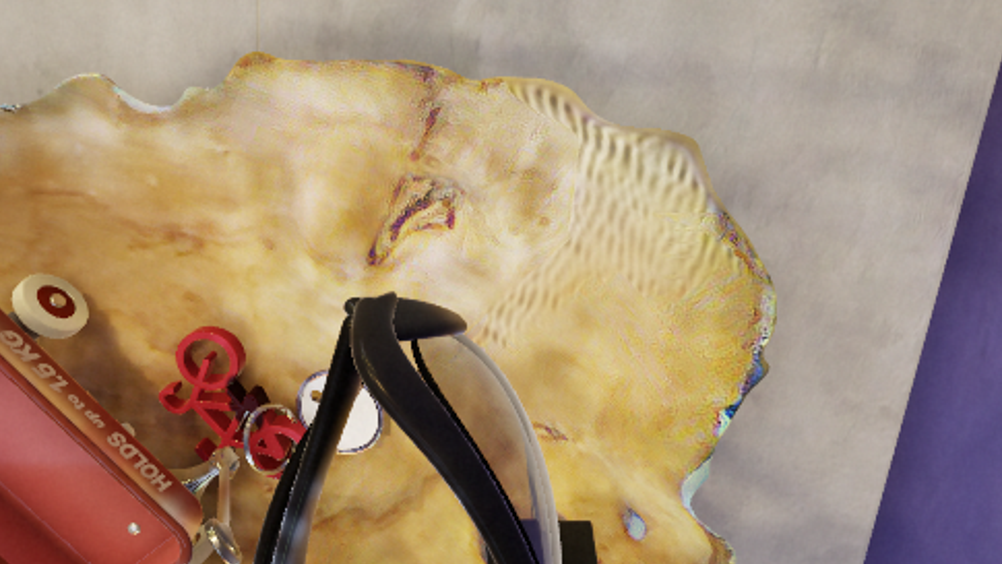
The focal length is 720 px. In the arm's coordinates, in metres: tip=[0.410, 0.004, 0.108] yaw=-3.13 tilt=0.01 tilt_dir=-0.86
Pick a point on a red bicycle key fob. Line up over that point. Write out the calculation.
Red bicycle key fob: at (261, 441)
Where the gripper would land: (536, 381)
Gap right in the picture: about -0.089 m
Gap up in the picture: about -0.030 m
Picture right, in the arm's axes = (cos(yaw), sin(yaw)) = (cos(-3.13), sin(-3.13)) = (-1.000, -0.012)
Picture up, in the arm's axes = (-sin(yaw), cos(yaw)) = (0.012, -1.000)
Move = gap right * picture right + gap up * picture up = -0.089 * (-1.000, -0.012) + (-0.030) * (0.012, -1.000) = (0.089, 0.031) m
Target = tip + move = (0.410, 0.004) + (0.089, 0.031) = (0.499, 0.035) m
Distance to move = sqrt(0.089^2 + 0.031^2) = 0.094 m
Lined up already (within 0.02 m)? 0.094 >= 0.02, so no
